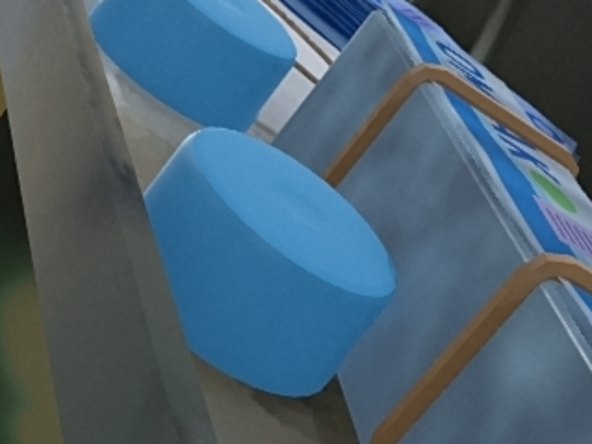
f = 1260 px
<question>From where this photo was taken, how far away is the spot at pixel 333,169?</question>
<answer>Approx. 186 millimeters</answer>
<question>Estimate the camera's range to the loose blue cap located at 286,264.</question>
<answer>Approx. 143 millimeters</answer>
<question>Quick one: depth of the spot at pixel 377,236?</question>
<answer>Approx. 171 millimeters</answer>
<question>Which is nearest the camera out of the spot at pixel 457,192 and the spot at pixel 383,25?</question>
<answer>The spot at pixel 457,192</answer>
<question>What's the distance from my viewpoint to the spot at pixel 179,270?</question>
<answer>Approx. 146 millimeters</answer>
